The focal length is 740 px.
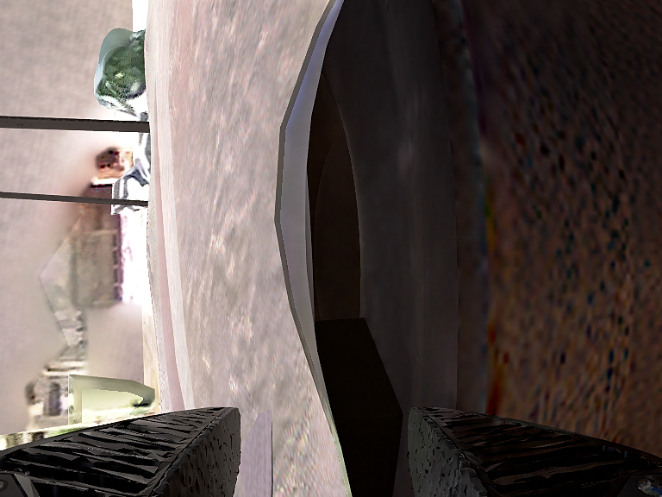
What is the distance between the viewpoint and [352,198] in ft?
1.319

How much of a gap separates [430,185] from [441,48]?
0.108ft

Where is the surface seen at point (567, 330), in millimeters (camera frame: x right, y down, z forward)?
(63, 22, 196)

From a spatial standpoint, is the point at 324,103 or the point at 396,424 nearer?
the point at 396,424

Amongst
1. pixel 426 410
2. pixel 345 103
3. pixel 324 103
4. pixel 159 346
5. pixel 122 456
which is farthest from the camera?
pixel 159 346

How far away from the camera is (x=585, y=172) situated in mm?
203

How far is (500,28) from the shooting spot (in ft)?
0.630

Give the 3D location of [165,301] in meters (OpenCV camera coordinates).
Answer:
(-0.083, 0.027, 0.372)

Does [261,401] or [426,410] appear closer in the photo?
[426,410]

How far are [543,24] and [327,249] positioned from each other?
24.8cm

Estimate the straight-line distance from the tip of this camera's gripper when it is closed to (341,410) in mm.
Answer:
77

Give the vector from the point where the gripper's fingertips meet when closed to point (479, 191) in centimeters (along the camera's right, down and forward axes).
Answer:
(3.6, -4.8, 3.1)

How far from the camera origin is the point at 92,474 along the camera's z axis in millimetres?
91

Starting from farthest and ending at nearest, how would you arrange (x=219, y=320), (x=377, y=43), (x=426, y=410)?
1. (x=377, y=43)
2. (x=219, y=320)
3. (x=426, y=410)

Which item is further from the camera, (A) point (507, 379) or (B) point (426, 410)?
(A) point (507, 379)

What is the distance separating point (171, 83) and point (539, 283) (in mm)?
153

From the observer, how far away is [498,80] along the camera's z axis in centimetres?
18.5

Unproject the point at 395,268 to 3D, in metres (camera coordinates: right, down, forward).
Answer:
(0.020, 0.006, 0.227)

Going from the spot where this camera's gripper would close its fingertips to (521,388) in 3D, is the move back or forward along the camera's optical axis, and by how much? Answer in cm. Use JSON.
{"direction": "forward", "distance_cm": 4.4}

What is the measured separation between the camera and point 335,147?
41.2cm

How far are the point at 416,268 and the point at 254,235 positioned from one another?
5.0 centimetres

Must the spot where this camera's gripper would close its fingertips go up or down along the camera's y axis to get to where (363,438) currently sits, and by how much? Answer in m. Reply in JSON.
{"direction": "down", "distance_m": 0.021}

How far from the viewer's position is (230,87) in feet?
0.618

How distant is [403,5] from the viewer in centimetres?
19.9

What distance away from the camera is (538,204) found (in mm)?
188

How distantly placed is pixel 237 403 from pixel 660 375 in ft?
0.417

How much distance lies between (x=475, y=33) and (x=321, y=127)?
231 millimetres
